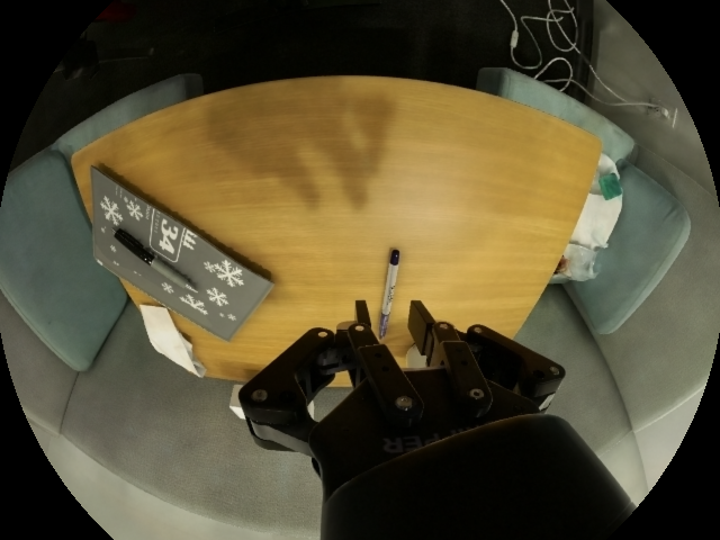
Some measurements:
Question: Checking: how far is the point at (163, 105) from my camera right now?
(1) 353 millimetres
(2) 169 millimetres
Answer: (1)

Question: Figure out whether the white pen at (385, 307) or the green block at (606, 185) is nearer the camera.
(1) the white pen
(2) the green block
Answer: (1)

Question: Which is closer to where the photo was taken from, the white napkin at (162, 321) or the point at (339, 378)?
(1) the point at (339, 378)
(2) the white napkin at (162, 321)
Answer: (2)

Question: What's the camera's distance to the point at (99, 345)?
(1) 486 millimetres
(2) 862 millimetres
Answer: (1)

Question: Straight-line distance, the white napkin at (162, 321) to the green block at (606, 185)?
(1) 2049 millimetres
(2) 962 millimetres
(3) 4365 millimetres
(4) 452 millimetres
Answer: (2)

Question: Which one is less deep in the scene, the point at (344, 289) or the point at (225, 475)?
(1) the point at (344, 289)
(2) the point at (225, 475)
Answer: (1)

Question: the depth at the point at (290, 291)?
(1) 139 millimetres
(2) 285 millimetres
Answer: (2)

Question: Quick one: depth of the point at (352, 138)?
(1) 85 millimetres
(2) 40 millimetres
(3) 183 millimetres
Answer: (3)

